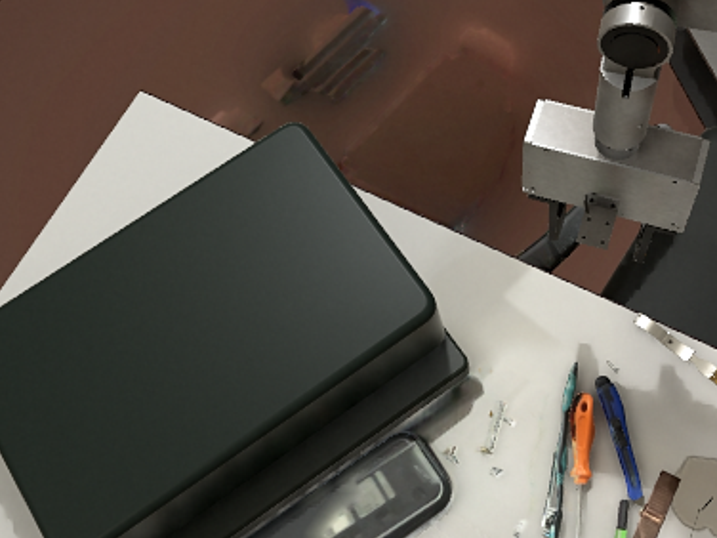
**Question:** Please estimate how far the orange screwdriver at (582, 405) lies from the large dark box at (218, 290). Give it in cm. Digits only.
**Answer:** 38.1

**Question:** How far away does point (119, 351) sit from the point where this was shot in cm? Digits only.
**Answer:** 102.1

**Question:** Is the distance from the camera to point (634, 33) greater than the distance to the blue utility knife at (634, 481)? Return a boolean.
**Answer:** false

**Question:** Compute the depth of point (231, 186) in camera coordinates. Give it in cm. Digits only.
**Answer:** 106.6

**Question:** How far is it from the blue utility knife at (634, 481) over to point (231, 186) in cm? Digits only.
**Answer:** 50.3

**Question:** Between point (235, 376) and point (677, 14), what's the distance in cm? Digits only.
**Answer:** 53.3

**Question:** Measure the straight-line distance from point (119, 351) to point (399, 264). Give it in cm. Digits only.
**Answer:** 28.3

